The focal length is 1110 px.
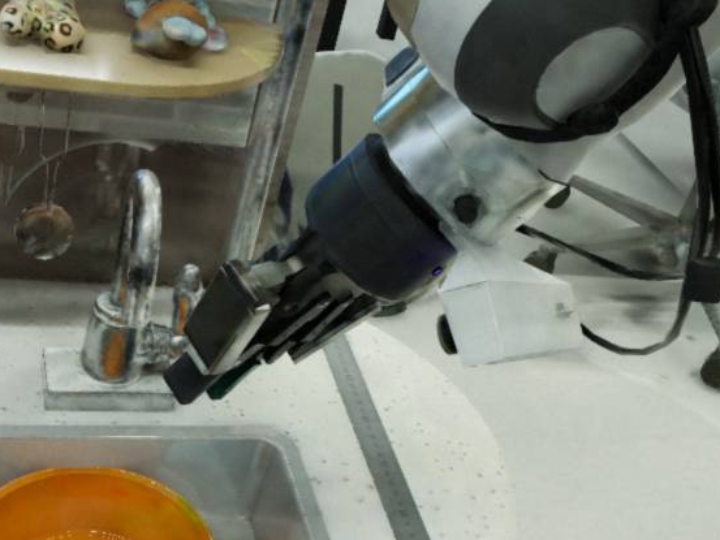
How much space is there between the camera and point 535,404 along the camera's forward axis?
1.939 m

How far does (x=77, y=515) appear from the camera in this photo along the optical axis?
76.1 cm

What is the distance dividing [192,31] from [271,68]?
0.251ft

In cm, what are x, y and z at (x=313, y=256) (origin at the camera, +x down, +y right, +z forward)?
(-0.6, -2.2, 53.0)

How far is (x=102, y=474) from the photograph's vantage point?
758 mm

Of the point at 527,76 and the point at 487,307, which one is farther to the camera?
the point at 487,307

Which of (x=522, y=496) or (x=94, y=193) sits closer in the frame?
(x=94, y=193)

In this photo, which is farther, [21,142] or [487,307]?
[21,142]

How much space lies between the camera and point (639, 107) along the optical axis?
49.1cm

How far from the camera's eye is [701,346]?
226.4 centimetres

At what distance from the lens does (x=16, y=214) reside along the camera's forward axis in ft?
2.794

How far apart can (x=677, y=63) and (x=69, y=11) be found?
370 millimetres

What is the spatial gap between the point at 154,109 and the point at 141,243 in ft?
0.638

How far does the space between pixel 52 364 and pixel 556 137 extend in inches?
18.28

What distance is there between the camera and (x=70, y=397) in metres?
0.761

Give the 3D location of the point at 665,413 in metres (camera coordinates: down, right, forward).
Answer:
(0.261, 0.557, 2.020)

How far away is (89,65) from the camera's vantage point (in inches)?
25.83

